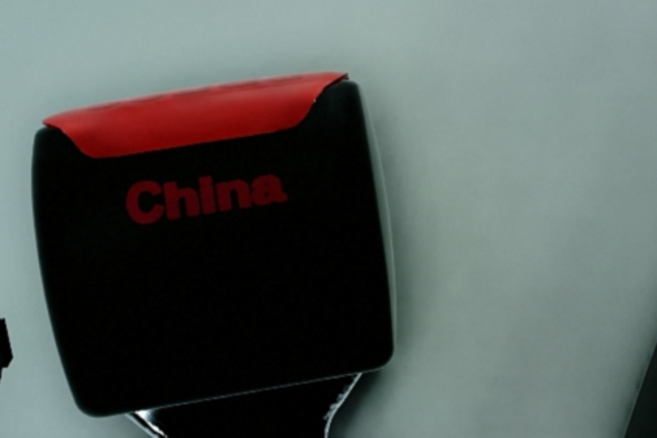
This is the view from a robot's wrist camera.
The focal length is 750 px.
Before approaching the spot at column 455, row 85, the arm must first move 0.7in to the right and 0.3in up.
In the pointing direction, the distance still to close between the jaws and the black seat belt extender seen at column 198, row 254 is 0.8in.
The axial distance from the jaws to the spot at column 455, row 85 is 2.6in.
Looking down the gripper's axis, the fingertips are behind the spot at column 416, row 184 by 2.2in.
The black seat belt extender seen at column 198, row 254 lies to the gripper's left.
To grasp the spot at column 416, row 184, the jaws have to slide right.
